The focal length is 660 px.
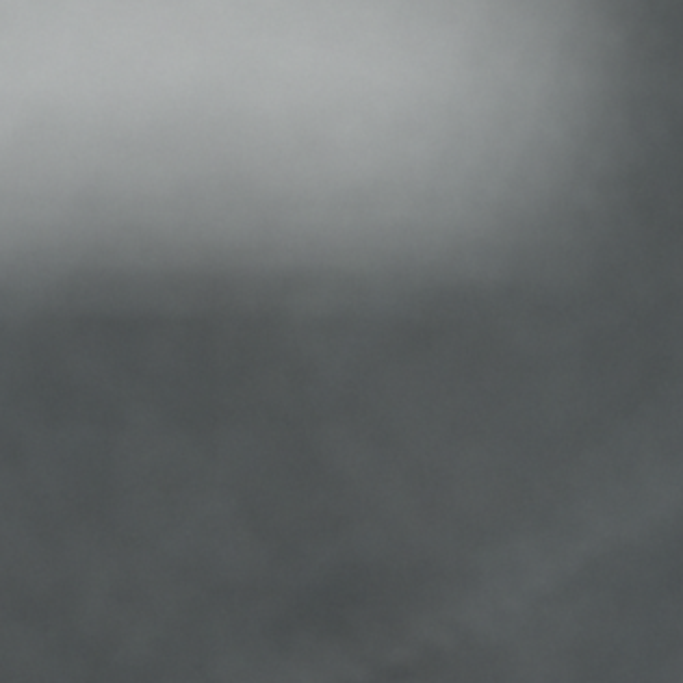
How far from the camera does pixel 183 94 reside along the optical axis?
45mm

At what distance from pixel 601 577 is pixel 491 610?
0.039ft

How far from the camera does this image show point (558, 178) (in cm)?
5.1

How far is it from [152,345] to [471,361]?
2.5cm

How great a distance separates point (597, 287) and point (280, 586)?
0.037 meters

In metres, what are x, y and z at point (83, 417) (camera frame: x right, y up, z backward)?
(-0.020, -0.005, -0.047)

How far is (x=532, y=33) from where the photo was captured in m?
0.049

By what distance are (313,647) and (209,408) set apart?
24mm

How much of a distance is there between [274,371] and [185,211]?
0.045ft

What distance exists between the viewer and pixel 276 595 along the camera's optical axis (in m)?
0.053

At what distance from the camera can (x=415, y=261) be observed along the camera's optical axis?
5.0 cm

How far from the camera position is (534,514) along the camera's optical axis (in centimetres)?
5.6

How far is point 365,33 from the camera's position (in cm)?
4.7

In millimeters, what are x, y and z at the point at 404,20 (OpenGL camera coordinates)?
(6, 25, -47)

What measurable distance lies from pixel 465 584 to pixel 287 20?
0.159 ft

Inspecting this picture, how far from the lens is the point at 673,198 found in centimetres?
5.3

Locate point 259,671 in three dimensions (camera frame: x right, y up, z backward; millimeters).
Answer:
(-7, -29, -54)

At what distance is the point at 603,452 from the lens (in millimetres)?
56
